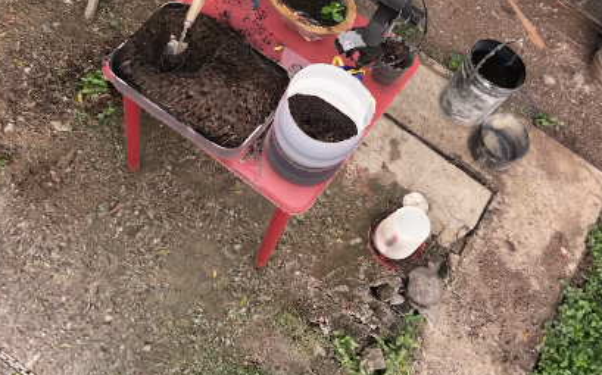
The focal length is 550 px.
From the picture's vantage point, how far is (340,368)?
2.167 metres

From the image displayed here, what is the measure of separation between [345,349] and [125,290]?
35.34 inches

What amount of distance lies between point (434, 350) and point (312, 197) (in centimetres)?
104.9

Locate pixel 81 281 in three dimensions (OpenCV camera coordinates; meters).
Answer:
(-0.855, 0.367, 2.080)

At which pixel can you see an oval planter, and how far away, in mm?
[306, 8], 1842 mm

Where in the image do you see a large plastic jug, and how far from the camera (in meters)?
(336, 112), 1.641 meters

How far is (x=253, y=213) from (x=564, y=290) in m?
1.469

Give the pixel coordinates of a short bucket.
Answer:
[492, 143]

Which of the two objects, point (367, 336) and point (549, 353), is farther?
point (549, 353)

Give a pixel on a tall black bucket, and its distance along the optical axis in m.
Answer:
(486, 63), 2.651 m

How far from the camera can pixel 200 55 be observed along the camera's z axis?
1.680m

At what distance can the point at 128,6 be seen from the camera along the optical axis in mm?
2653

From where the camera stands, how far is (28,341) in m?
1.951

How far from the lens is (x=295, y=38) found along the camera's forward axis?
1.888 metres

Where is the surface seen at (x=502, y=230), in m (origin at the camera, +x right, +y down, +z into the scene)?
(0.933, 0.200, 2.620)

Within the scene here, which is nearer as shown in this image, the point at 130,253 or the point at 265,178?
the point at 265,178

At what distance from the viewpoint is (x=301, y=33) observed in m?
1.887

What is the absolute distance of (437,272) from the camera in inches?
95.39

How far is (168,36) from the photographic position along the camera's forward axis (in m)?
1.714

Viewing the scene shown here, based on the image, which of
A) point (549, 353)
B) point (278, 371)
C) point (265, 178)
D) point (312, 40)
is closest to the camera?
point (265, 178)

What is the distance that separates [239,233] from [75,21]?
128.8 centimetres
